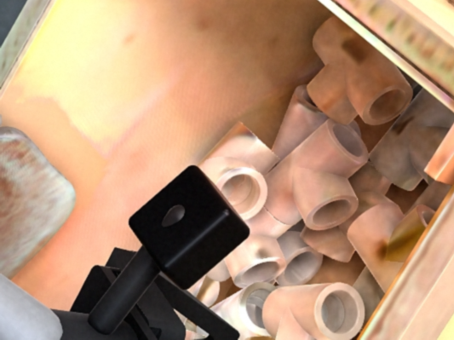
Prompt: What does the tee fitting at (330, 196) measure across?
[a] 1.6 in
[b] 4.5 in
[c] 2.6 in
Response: [c] 2.6 in

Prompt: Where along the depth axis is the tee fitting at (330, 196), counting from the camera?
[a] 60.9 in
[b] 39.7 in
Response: [b] 39.7 in

